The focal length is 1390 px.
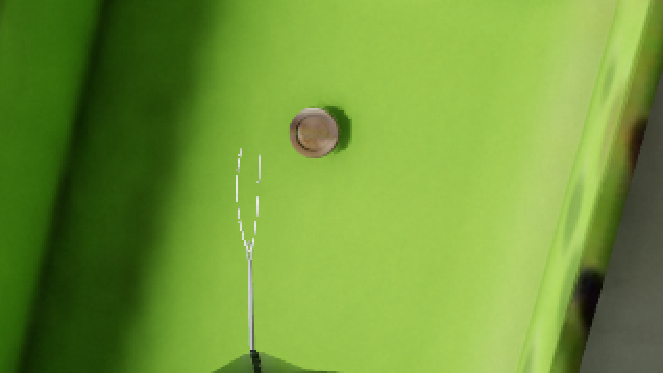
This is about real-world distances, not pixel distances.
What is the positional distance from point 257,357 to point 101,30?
0.363ft

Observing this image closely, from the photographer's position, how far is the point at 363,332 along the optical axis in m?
0.303

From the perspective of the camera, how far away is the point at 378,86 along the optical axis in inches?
11.76

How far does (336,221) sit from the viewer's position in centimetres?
30.2

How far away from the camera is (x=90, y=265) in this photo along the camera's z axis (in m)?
0.311

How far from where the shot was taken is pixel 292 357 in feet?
1.002

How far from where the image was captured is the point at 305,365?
30.5 cm

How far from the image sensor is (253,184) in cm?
30.4

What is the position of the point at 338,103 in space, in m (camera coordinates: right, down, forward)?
(0.001, -0.018, 0.300)

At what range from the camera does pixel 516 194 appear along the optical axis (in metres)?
0.296

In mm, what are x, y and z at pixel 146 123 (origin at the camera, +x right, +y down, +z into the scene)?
(-41, -14, 307)

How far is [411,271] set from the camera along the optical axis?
0.985 feet

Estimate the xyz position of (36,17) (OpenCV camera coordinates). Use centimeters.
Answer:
(-5.9, -3.4, 27.7)
